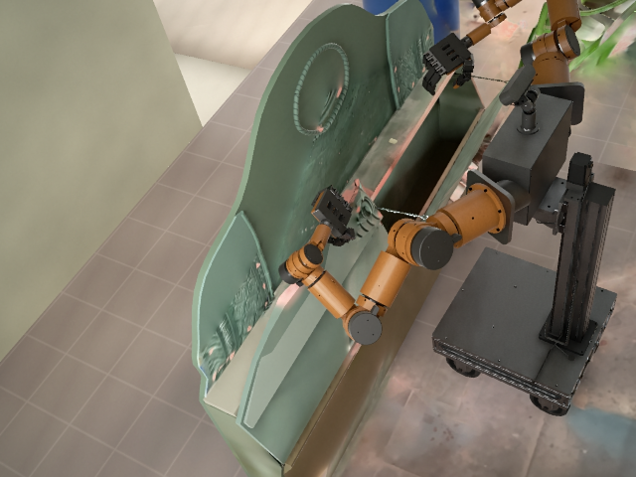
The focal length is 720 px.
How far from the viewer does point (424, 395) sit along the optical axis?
3.351 meters

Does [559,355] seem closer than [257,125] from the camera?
No

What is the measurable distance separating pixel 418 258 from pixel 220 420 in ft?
3.000

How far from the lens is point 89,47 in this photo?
3830mm

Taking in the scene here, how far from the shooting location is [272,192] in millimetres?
2390

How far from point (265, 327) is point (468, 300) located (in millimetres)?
1119

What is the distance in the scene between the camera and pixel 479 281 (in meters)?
3.208

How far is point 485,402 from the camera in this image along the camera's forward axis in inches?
128.92

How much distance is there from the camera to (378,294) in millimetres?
2191

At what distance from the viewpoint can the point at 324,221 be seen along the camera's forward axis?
7.670 feet

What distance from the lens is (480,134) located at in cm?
300.0

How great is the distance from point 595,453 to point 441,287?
1077mm

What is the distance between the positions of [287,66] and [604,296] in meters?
1.719

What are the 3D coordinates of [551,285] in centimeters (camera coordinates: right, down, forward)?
(101.0, 20.5, 313.1)

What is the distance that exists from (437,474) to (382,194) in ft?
4.071

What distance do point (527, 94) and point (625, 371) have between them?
65.51 inches

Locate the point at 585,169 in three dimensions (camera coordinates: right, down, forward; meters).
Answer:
(0.836, -0.216, 2.256)

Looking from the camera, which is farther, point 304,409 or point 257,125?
point 304,409

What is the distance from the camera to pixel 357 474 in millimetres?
3167

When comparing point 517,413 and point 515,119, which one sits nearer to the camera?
point 515,119

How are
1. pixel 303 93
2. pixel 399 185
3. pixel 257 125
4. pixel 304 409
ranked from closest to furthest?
1. pixel 257 125
2. pixel 303 93
3. pixel 304 409
4. pixel 399 185

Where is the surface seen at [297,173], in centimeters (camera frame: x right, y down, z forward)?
(-7.1, -22.5, 250.1)

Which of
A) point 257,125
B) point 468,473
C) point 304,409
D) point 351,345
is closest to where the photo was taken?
point 257,125
